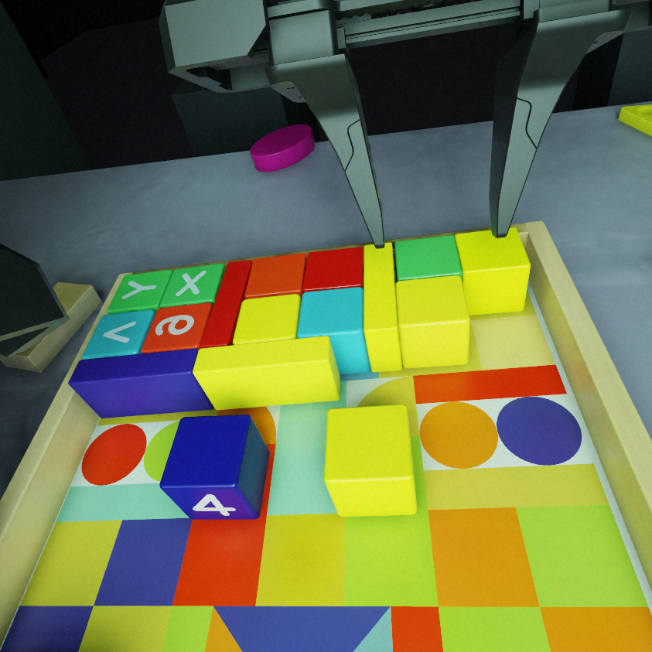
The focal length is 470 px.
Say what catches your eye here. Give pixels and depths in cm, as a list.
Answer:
- blue bar (154, 387): 20.9 cm
- orange block (285, 273): 23.4 cm
- light blue block (111, 333): 22.7 cm
- dark blue cube (227, 476): 16.4 cm
- yellow block (447, 322): 19.3 cm
- yellow bar (255, 384): 20.4 cm

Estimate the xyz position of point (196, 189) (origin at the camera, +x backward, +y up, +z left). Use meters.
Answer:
(-0.389, 0.114, 0.108)

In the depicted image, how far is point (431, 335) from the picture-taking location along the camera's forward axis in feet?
0.65

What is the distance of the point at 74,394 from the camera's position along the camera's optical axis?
0.21m

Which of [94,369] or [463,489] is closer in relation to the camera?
[463,489]

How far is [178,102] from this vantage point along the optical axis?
58.4 cm

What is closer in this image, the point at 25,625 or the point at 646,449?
the point at 646,449

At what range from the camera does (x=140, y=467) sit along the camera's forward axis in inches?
8.17

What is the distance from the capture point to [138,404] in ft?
0.72

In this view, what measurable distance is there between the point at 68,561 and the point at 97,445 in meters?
0.05

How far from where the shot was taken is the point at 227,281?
23.9 cm

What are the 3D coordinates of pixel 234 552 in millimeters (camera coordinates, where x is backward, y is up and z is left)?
(-175, -83, 34)

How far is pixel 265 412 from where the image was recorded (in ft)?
0.71

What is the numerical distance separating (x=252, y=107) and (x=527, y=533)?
21.91 inches

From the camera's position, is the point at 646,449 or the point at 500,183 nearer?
the point at 646,449

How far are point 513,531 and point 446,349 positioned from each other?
0.07 metres

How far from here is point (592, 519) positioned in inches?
6.33

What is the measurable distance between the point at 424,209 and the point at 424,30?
14.8cm
